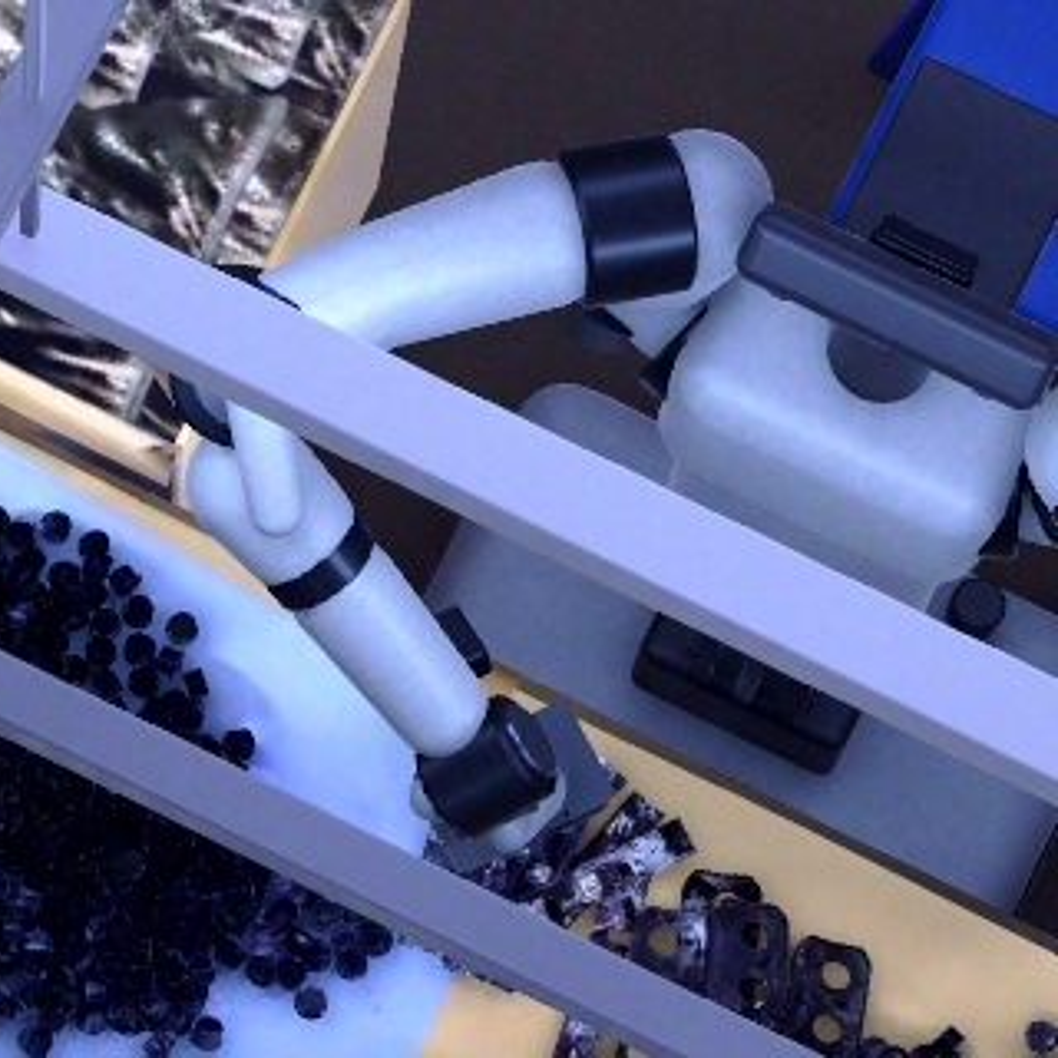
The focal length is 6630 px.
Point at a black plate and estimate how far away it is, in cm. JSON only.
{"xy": [729, 927], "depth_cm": 409.5}
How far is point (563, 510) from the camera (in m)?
3.222
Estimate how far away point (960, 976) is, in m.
4.104
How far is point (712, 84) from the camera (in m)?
5.052
